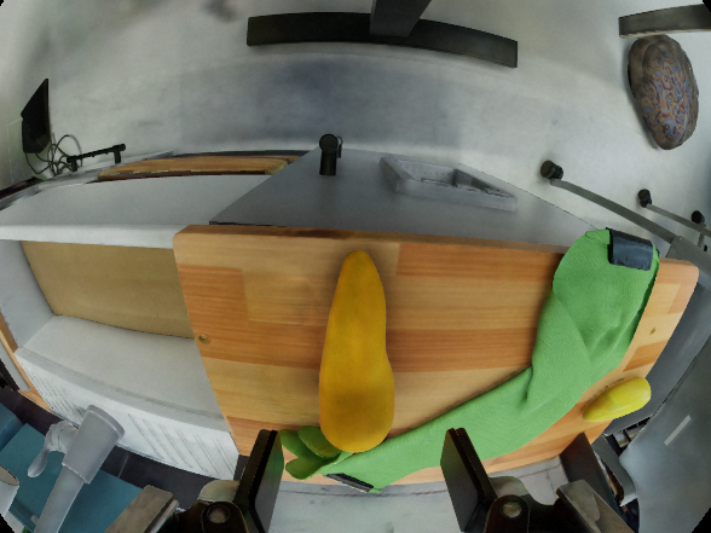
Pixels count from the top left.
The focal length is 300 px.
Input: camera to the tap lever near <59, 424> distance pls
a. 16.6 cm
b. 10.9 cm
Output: a. 16.6 cm
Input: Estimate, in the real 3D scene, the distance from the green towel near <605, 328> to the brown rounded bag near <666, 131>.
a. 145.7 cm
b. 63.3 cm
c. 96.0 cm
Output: c. 96.0 cm
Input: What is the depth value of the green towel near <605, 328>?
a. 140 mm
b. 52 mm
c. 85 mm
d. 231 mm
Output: a. 140 mm
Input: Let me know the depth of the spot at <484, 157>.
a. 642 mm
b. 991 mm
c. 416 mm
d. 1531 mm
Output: a. 642 mm
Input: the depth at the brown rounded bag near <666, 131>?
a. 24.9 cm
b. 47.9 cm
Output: b. 47.9 cm
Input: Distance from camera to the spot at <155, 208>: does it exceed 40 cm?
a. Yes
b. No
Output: b. No
